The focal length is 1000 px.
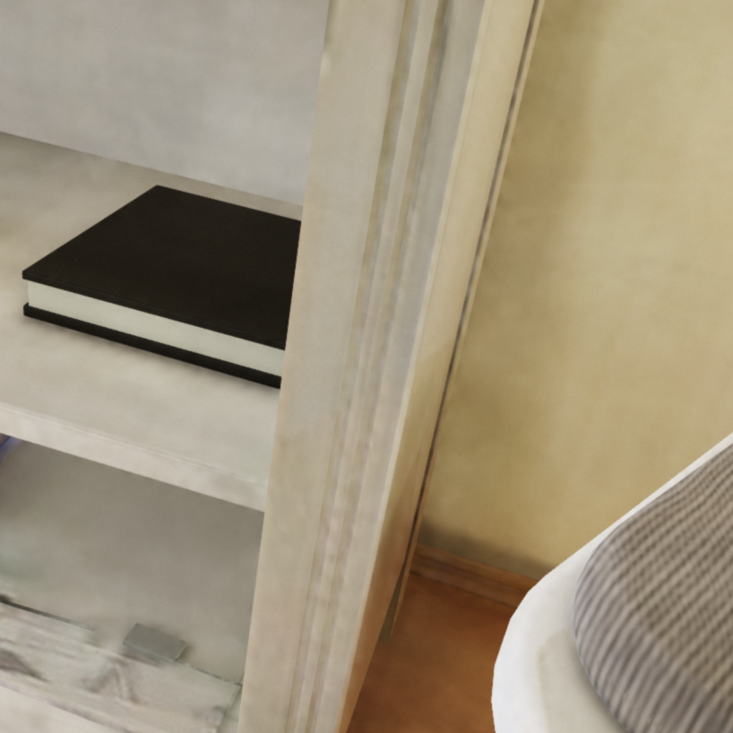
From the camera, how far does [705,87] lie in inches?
25.39

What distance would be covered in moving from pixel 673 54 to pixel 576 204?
117 mm

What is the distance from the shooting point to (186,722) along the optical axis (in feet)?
1.792

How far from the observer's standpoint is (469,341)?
0.782 metres

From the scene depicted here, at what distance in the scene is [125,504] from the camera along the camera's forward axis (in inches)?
26.97

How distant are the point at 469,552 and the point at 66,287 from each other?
488mm

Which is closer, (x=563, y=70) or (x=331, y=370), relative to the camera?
(x=331, y=370)

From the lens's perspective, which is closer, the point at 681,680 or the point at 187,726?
the point at 681,680

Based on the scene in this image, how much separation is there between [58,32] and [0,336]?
27.5 cm

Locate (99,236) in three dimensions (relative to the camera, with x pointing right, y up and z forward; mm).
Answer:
(-149, 73, 562)

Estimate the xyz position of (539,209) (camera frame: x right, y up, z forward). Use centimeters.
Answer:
(12.3, 11.2, 71.5)

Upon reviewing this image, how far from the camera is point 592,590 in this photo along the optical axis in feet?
0.650

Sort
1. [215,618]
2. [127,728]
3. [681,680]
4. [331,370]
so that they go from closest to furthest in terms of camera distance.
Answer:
[681,680]
[331,370]
[127,728]
[215,618]

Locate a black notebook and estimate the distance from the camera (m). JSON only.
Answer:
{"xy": [224, 300], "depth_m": 0.517}

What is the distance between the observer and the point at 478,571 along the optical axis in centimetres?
88.4

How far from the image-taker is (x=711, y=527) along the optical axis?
21.2cm

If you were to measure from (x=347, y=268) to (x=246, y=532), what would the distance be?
0.358 m

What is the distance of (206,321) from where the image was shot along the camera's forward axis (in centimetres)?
49.6
